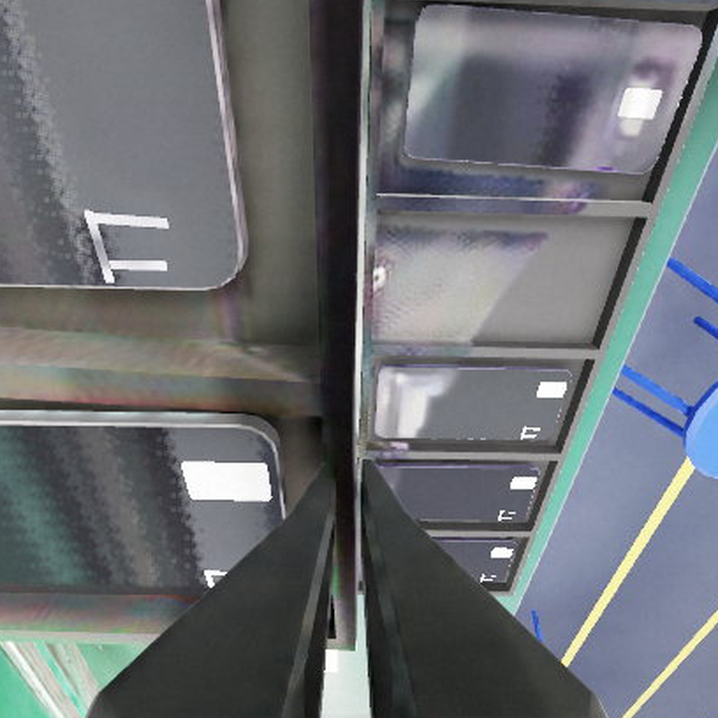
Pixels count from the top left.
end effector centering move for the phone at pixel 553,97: right 5 inches, then up 4 inches
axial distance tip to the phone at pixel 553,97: 8 inches
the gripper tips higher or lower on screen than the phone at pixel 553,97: lower
